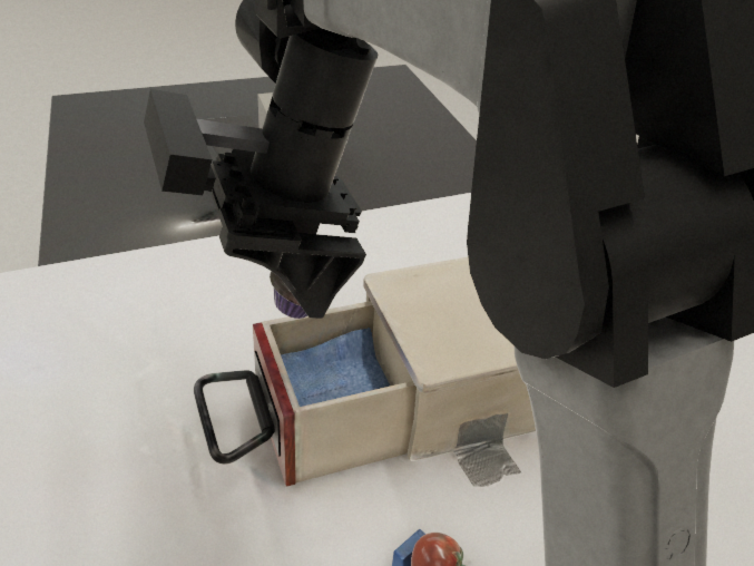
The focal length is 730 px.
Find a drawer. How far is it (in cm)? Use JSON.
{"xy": [330, 445], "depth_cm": 61.7}
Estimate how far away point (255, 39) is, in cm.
49.3
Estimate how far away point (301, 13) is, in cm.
40.0
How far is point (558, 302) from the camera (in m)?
0.235
